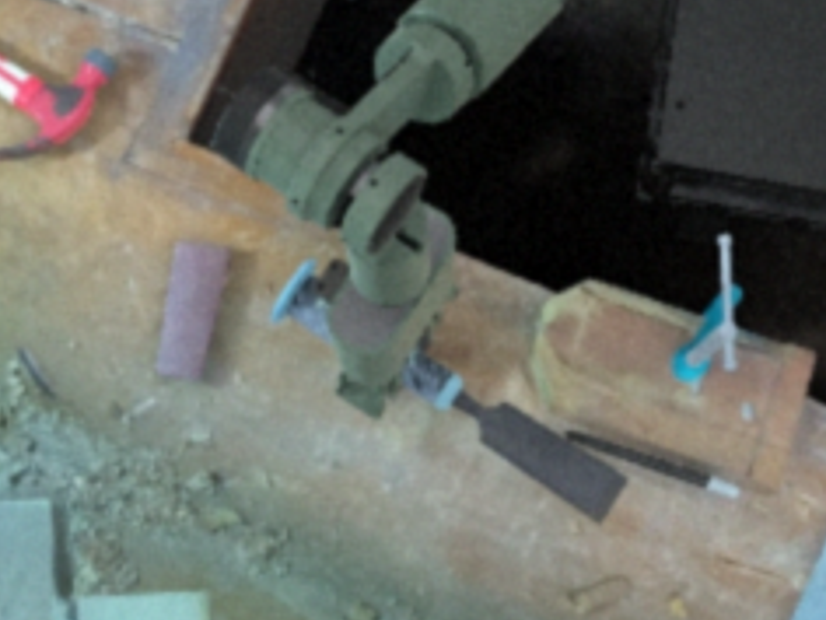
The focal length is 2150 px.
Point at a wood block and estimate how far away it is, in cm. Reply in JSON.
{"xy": [712, 432], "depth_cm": 150.4}
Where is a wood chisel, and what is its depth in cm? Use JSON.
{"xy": [530, 446], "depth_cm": 145.1}
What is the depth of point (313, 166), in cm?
112.0
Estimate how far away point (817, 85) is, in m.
2.075
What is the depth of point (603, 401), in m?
1.511
